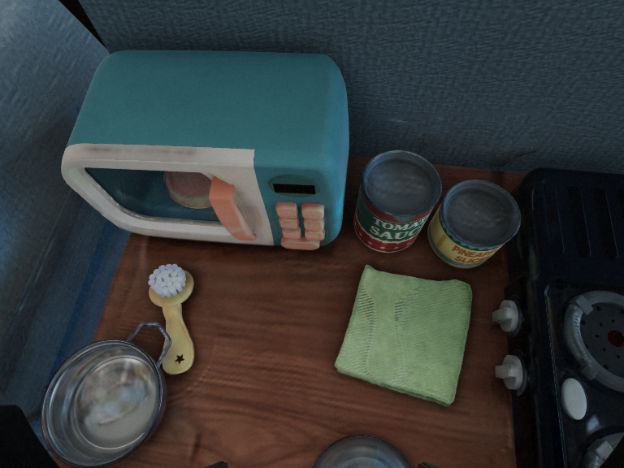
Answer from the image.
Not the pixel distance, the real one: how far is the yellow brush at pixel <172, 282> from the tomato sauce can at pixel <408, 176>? From the yellow brush at pixel <172, 282> to the tomato sauce can at pixel <408, 176> it is 23.4 cm.
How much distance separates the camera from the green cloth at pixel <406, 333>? The green cloth at pixel <406, 333> lies at roughly 37.4 cm from the camera.
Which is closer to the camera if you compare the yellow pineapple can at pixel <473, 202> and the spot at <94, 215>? Of the yellow pineapple can at pixel <473, 202> and the spot at <94, 215>, the lower depth value goes to the yellow pineapple can at pixel <473, 202>.
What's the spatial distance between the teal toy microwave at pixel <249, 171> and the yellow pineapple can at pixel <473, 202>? In the real scene, the teal toy microwave at pixel <249, 171> and the yellow pineapple can at pixel <473, 202> are separated by 21.6 cm, point to point.
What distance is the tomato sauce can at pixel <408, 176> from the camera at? The z-distance from the camera to the tomato sauce can at pixel <408, 176> is 36.4 cm.
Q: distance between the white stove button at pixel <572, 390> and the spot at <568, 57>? The distance separating the white stove button at pixel <572, 390> and the spot at <568, 57> is roughly 25.8 cm.
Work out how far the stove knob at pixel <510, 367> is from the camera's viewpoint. The distance from the camera to the stove knob at pixel <510, 367> is 33.9 cm.
